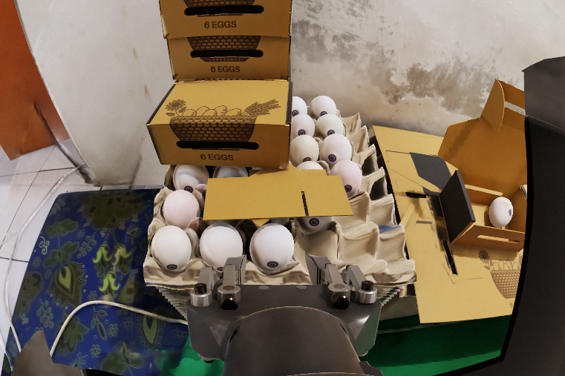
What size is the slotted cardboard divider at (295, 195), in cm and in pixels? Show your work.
True span ≈ 14.4 cm
Opposite edges: (204, 199), (346, 194)
Span in the image = sqrt((346 - 204)^2 + (199 - 194)^2) = 142 px
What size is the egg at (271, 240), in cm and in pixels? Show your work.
True span ≈ 4.8 cm
Opposite edges: (271, 223), (271, 271)
Span in the image = 271 - 223 = 48 px
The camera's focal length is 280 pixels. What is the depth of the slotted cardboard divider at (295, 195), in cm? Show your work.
Depth = focal length * true span / span in the image = 280 * 14.4 / 142 = 28.4 cm
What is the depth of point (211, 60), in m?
0.295
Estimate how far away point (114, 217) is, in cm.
53.6
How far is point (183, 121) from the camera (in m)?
0.254
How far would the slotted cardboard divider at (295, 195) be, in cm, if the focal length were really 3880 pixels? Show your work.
Depth = focal length * true span / span in the image = 3880 * 14.4 / 142 = 393.5 cm
